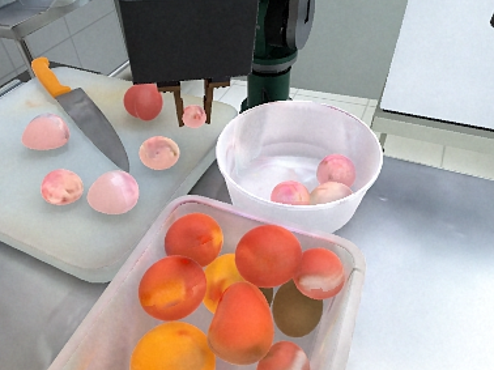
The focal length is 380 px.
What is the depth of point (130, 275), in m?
0.322
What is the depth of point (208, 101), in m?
0.471
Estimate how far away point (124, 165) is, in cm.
50.3
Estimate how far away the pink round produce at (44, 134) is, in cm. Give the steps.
Real size ≈ 4.5 cm
Edges: (40, 115), (48, 148)
Size in the image = √((48 − 40)² + (148 − 115)²) = 34 px
Distance from the camera = focal length × real size ÷ size in the image = 380 × 4.5 ÷ 34 = 50.3 cm
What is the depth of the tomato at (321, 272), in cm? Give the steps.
Real size ≈ 4.2 cm
Edges: (312, 297), (329, 251)
Size in the image = √((329 − 312)² + (297 − 251)²) = 49 px
Distance from the camera = focal length × real size ÷ size in the image = 380 × 4.2 ÷ 49 = 32.6 cm
